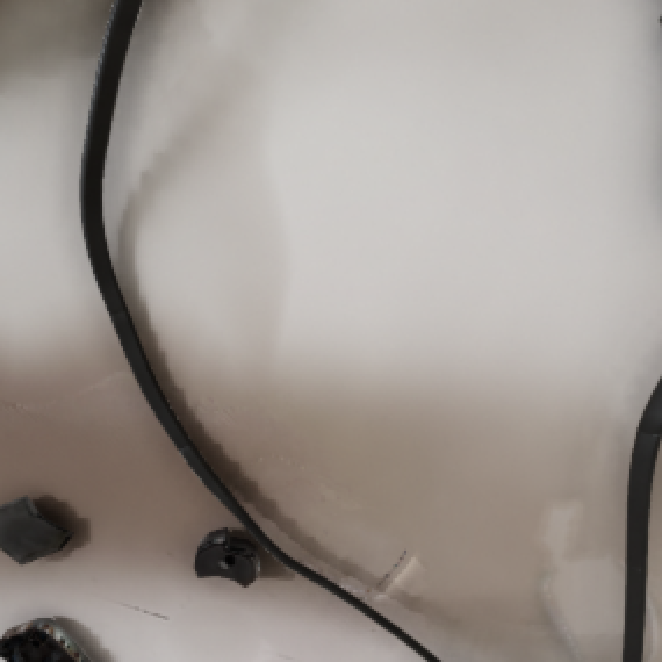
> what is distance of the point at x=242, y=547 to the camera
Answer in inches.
I'd estimate 4.2 in.
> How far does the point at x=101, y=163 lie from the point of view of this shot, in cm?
The depth is 8.5 cm.
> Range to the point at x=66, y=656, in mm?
The camera is 107 mm from the point at x=66, y=656.
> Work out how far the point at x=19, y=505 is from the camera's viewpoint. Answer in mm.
Approximately 96 mm.
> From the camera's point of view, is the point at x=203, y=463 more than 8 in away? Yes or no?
no
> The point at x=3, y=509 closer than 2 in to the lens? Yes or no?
no
